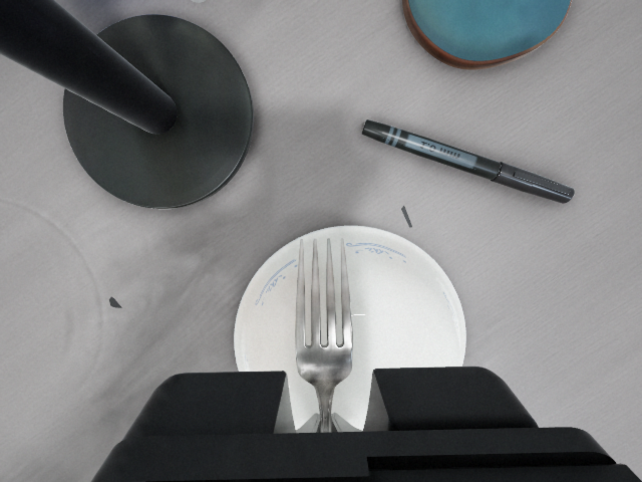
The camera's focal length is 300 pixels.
<question>Give me the direct distance from the silver fork at <327, 371> to the black marker at <478, 162>.</question>
<answer>roughly 151 mm</answer>
<question>Between the black marker at <478, 162> and the silver fork at <327, 371>, which is nearer the lens?</question>
<answer>the silver fork</answer>
<question>Report the point-to-point distance between the surface at <561, 119> and the surface at <53, 117>.</question>
<answer>roughly 328 mm</answer>
<question>Between the surface at <95, 402> and the surface at <292, 401>, which is nearer the lens?</question>
<answer>the surface at <292, 401></answer>
<question>From this vantage point, how far off is the surface at <53, 117>?</question>
<answer>roughly 191 mm</answer>
<question>Judging from the image, how far is the surface at <32, 231> from the surface at <292, 401>?</question>
<answer>roughly 202 mm</answer>
<question>Say the depth of the surface at <637, 212>.</question>
<answer>roughly 196 mm</answer>
<question>i need the depth for the surface at <32, 231></question>
<answer>roughly 196 mm</answer>
